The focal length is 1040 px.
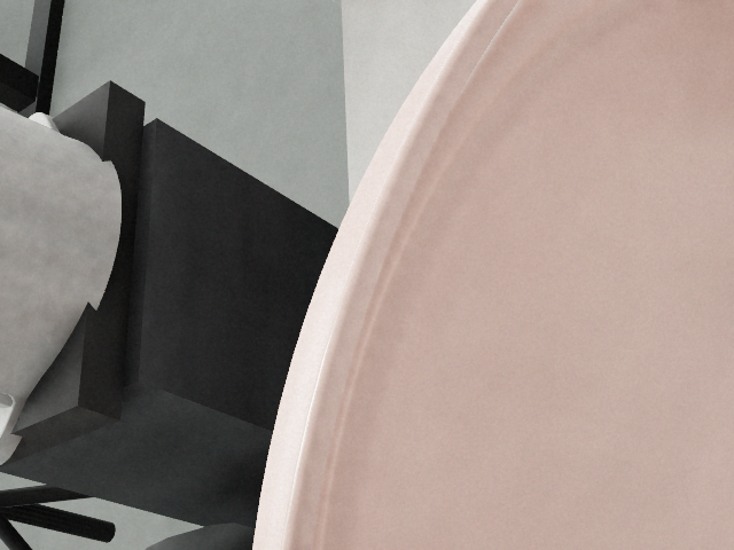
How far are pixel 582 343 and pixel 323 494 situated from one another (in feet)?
0.155

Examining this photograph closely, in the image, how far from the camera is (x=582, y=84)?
0.445 feet

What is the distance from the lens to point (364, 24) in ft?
1.409

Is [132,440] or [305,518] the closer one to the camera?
[305,518]

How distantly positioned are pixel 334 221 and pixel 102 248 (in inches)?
42.82

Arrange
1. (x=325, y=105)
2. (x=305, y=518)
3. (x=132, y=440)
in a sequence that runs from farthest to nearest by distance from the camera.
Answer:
(x=325, y=105) → (x=132, y=440) → (x=305, y=518)

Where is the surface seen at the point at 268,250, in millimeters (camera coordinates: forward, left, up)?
(546, 51, 13)

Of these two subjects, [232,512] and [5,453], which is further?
[232,512]

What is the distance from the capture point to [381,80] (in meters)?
0.409

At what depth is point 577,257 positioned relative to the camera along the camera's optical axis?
13.7 cm

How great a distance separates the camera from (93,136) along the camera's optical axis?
1.629ft

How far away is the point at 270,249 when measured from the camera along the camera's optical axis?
0.547 m

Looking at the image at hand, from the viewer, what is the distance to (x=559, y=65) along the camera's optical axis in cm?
13.2

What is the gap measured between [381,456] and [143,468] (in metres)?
0.444

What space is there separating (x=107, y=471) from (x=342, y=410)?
460 millimetres

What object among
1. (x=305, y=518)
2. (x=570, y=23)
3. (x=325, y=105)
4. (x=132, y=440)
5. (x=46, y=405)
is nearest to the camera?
(x=305, y=518)

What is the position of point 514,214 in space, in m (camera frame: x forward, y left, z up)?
(0.129, -0.018, 0.007)

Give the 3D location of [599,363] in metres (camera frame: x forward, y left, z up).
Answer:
(0.141, -0.031, -0.012)

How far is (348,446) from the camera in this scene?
11.2cm

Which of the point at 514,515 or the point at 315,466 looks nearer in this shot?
the point at 315,466

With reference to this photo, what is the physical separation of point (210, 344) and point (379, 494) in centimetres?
37.6

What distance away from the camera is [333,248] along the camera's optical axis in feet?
0.328
